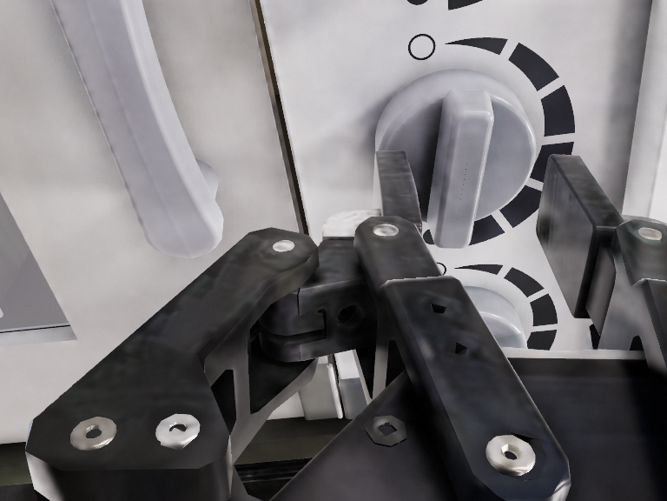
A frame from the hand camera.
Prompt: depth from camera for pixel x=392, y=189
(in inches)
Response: Estimated at 5.7 in.

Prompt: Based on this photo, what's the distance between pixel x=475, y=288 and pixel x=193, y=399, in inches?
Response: Approximately 5.5 in.

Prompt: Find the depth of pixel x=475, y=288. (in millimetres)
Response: That's 214 mm.

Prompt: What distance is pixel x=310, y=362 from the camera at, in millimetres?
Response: I'd say 128 mm.

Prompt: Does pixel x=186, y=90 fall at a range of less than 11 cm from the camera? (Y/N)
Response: N

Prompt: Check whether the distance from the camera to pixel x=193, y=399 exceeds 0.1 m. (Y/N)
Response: N

